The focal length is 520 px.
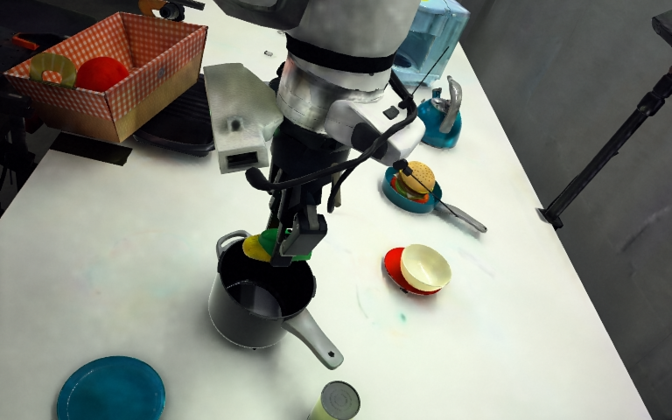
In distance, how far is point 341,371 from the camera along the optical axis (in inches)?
24.88

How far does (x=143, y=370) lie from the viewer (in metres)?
0.551

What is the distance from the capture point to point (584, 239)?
5.243ft

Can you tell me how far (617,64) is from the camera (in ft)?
5.241

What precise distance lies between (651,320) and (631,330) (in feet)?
0.222

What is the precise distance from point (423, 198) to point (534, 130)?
1171 mm

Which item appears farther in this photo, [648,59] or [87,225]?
[648,59]

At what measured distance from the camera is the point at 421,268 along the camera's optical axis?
79.8 centimetres

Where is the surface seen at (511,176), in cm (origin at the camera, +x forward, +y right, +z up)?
(114.4, 39.0, 7.5)

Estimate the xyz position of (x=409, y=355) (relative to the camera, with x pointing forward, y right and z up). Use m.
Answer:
(0.682, 0.098, -0.193)

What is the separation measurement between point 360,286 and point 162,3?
1.897ft

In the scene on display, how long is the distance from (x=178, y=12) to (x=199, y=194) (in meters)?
0.340

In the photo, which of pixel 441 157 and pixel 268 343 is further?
pixel 441 157

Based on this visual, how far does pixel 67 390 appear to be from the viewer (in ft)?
1.678

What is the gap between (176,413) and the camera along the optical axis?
533 millimetres

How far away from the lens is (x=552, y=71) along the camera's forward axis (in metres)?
1.861

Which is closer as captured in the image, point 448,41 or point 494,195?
point 494,195
